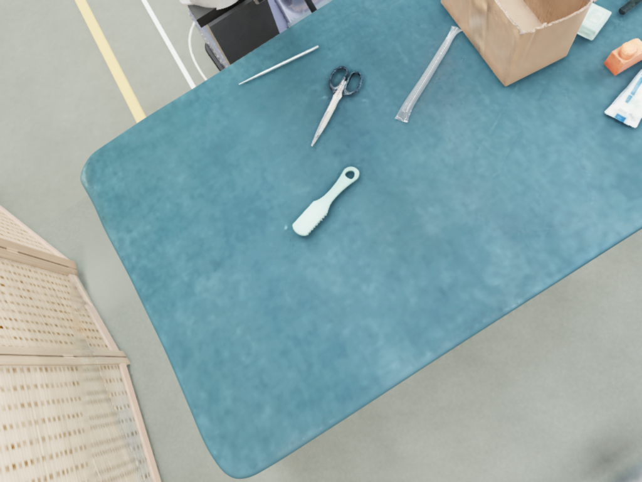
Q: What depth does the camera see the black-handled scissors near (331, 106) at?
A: about 936 millimeters
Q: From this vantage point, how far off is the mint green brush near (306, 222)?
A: about 867 millimeters
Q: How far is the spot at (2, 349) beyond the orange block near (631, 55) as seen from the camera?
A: about 314 millimeters
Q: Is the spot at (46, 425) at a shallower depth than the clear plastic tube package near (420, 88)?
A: nope
